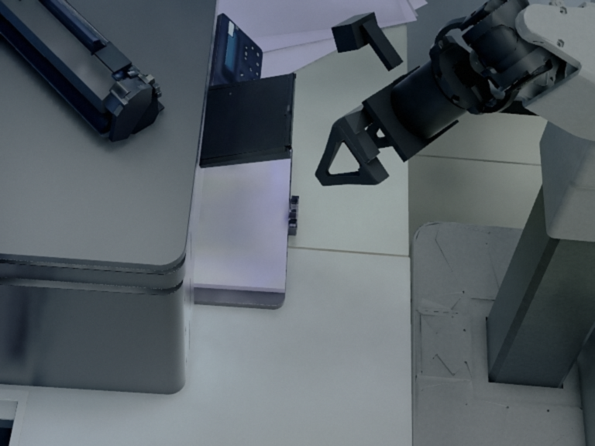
What is the distance between the camera and the white paper sheet at (300,38)? Use a full sentence.
Relative to the camera, the white paper sheet at (300,38) sits at a depth of 5.1 ft.

Answer this for the image: pixel (298,44) closer to the camera than pixel (295,417)?
no

Estimate the real-world distance between the white paper sheet at (300,38) and the black toner cartridge at (97,88). Use a full sentence.
The distance separating the white paper sheet at (300,38) and the black toner cartridge at (97,88) is roughly 1.7 ft.

Please determine how far apart pixel (156,406) and pixel (295,417) are. Tell me briefly.
The 3D distance between pixel (156,406) and pixel (295,417) comes to 0.5 ft.

What's the distance to the black toner cartridge at (97,88) from the camera position? Use a full sentence.
The black toner cartridge at (97,88) is at a depth of 3.5 ft.

Not the pixel distance, the real one: how far is pixel (274,263) from pixel (298,44)? Tell me briefly.
Pixel (274,263) and pixel (298,44) are 1.2 ft apart.

